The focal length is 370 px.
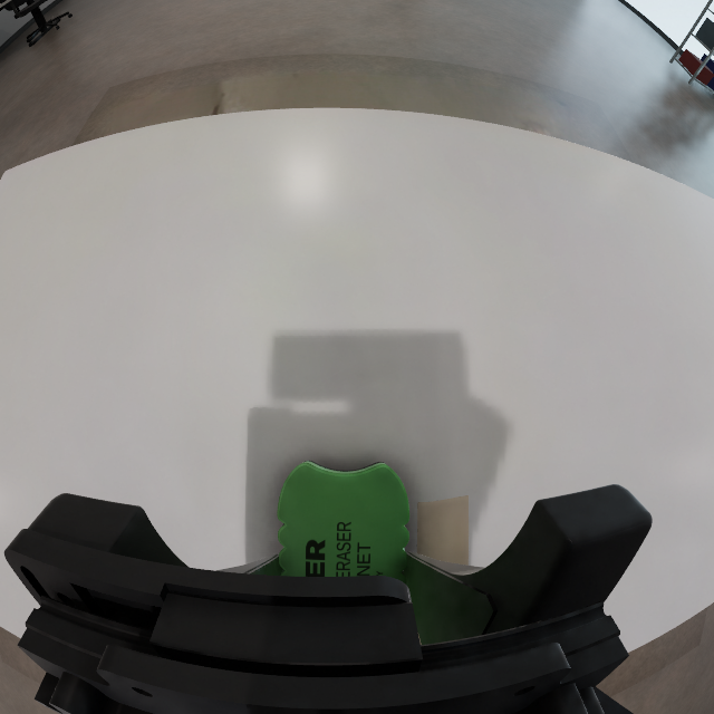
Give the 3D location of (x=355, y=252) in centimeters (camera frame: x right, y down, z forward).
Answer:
(-0.1, -5.7, 19.5)

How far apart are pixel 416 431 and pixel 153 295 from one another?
0.160 m

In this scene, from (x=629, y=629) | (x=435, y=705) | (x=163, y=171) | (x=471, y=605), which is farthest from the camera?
(x=163, y=171)

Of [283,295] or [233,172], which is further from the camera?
[233,172]

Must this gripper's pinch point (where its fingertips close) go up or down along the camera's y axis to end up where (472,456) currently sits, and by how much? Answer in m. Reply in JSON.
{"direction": "up", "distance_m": 0.041}

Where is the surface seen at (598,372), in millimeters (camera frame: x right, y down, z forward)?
(142, 9, 183)

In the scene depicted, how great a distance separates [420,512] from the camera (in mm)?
159

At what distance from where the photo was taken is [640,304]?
0.653 ft

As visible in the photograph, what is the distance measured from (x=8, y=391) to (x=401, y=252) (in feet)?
0.876

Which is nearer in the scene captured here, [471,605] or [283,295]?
[471,605]

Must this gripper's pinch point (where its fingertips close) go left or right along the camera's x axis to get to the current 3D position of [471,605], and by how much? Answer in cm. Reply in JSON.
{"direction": "right", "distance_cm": 3.4}

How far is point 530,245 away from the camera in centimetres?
20.4

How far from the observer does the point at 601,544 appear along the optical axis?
0.136 feet

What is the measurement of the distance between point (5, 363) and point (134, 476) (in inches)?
5.41

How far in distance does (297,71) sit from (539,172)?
165.6 cm

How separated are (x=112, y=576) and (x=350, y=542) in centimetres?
12.0

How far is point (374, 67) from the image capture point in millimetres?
1346

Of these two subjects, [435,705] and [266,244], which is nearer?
[435,705]

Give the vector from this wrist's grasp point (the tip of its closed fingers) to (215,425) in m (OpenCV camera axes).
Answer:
(-0.061, -0.056, 0.023)

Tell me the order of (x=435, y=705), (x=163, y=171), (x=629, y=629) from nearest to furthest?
(x=435, y=705), (x=629, y=629), (x=163, y=171)

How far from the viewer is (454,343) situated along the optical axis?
183 mm

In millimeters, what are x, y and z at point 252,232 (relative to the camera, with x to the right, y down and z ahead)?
(-60, -72, 196)

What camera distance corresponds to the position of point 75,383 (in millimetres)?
166

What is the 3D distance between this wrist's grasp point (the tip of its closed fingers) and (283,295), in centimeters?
13.3

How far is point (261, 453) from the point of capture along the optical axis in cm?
16.3

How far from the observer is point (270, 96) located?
1.250m

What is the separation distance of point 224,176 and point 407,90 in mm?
1540
